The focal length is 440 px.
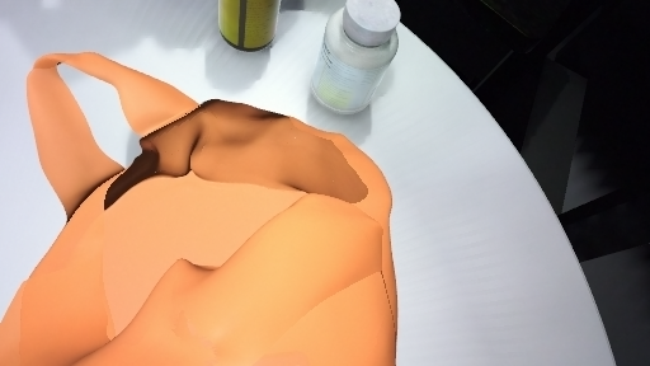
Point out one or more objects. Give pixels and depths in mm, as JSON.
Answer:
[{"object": "white pill bottle", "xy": [345, 65], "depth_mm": 323}]

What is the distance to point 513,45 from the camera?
513 millimetres

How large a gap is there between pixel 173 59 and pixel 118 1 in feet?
0.24

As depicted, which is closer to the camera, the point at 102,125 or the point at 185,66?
the point at 102,125

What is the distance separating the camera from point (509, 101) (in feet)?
6.18

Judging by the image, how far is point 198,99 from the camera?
0.36 m

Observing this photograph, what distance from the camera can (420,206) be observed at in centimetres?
36.3

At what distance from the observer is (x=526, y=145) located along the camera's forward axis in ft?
5.90

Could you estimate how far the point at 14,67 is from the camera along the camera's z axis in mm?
336

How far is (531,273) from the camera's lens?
0.36 metres

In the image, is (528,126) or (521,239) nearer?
(521,239)

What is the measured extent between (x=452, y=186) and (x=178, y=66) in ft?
0.82

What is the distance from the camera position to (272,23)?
0.36 metres

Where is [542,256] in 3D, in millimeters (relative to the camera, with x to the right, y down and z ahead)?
(182, 61, 369)

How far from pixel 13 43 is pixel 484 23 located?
469 mm

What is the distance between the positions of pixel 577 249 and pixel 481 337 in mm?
1288

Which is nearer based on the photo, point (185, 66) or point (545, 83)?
point (185, 66)

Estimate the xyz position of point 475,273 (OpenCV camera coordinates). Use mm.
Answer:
(119, 72, 350)
